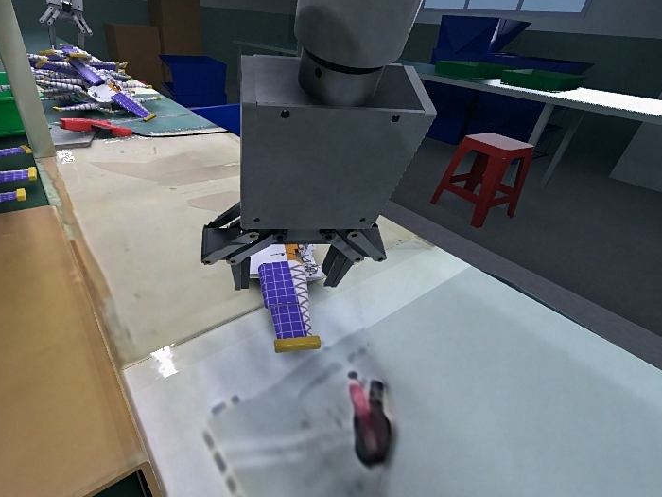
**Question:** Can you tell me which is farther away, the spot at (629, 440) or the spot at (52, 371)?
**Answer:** The spot at (629, 440), by depth.

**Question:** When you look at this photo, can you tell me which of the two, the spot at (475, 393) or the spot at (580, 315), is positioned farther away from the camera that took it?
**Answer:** The spot at (580, 315), by depth.

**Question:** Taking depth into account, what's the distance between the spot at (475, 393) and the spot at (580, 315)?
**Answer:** They're about 168.5 cm apart.

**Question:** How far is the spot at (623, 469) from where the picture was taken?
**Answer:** Maybe 29.3 cm.

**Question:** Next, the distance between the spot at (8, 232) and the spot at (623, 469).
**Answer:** They're about 57.9 cm apart.

